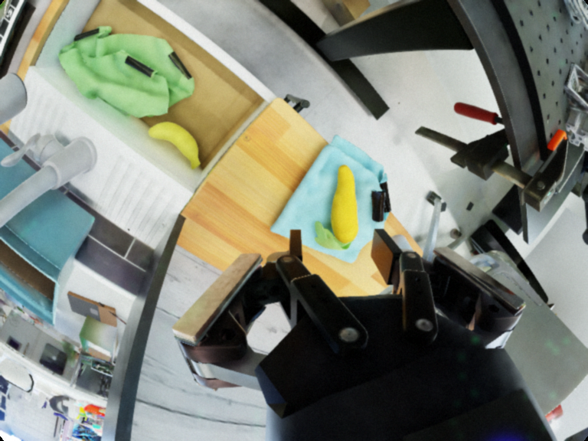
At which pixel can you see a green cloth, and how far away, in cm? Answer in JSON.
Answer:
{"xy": [129, 76], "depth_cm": 26.2}

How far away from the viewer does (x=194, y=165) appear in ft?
1.144

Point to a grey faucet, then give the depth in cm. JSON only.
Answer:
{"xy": [20, 193], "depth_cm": 12.9}

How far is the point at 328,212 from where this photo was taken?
33.9 centimetres

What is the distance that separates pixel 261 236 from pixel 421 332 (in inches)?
11.93

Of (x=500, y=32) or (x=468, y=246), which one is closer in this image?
(x=500, y=32)

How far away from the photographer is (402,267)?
11.2cm

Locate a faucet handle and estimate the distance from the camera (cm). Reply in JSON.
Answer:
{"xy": [43, 142], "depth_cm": 17.2}

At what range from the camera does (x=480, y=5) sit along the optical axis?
9.9 centimetres

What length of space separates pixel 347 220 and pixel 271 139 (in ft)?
0.449

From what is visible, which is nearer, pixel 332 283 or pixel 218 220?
pixel 218 220

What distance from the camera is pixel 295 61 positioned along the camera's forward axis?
71.1cm

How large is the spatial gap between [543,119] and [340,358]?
0.907ft

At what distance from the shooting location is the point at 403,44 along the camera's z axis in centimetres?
31.9

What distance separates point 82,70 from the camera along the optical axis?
0.215 metres

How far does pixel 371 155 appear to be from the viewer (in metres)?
0.941

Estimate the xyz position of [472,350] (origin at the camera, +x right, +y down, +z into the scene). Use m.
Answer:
(0.038, 0.027, 0.039)

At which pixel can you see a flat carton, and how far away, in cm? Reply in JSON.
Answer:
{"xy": [76, 299], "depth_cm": 104.2}

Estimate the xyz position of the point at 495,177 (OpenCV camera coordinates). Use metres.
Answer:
(1.177, -0.252, 1.121)

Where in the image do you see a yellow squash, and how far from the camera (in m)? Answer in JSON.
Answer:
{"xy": [340, 209], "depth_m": 0.309}

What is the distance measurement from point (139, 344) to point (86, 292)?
4.670 ft

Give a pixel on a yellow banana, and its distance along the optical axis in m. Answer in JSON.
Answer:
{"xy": [159, 129], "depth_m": 0.310}

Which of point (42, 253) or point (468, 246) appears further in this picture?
point (468, 246)
